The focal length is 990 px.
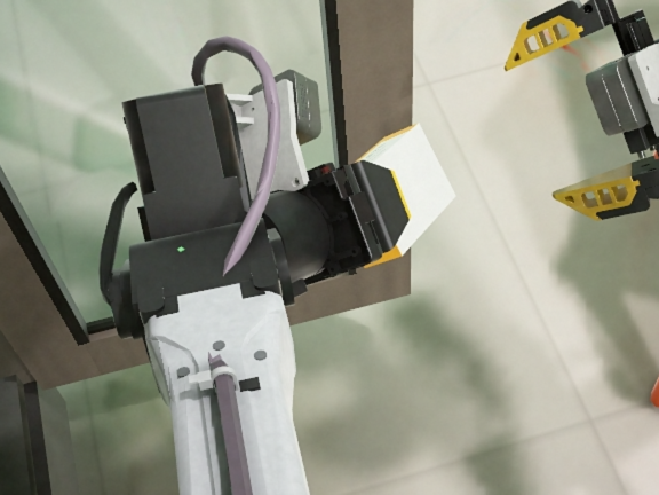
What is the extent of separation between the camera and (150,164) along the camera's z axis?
1.656 feet

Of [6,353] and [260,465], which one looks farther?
[6,353]

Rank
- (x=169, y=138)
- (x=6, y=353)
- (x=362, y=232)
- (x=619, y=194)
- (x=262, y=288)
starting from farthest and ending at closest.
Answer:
(x=6, y=353), (x=619, y=194), (x=362, y=232), (x=169, y=138), (x=262, y=288)

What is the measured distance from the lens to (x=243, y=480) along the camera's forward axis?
0.342 m

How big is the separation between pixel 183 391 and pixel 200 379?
1.7 centimetres

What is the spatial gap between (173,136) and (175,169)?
0.054ft

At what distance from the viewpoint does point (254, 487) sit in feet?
1.153

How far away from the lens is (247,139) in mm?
625

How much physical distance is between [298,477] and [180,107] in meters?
0.221

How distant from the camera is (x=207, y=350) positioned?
41.0 centimetres

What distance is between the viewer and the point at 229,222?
0.513m

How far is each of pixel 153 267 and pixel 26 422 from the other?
712 mm

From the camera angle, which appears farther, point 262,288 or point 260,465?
point 262,288

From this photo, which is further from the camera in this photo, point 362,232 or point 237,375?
point 362,232

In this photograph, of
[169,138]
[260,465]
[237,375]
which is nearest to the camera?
[260,465]

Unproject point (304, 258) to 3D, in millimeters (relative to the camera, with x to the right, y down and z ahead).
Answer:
(-15, 6, 587)

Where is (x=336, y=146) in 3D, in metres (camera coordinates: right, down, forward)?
(0.007, -0.092, 0.895)

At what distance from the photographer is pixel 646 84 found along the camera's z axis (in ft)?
1.942

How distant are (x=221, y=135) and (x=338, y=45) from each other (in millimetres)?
286

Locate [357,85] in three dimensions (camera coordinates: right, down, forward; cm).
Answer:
(2.4, -13.7, 83.6)

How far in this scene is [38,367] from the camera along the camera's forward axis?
106.5 centimetres

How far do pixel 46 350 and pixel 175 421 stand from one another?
698mm

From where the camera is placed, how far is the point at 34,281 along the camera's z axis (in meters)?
0.940
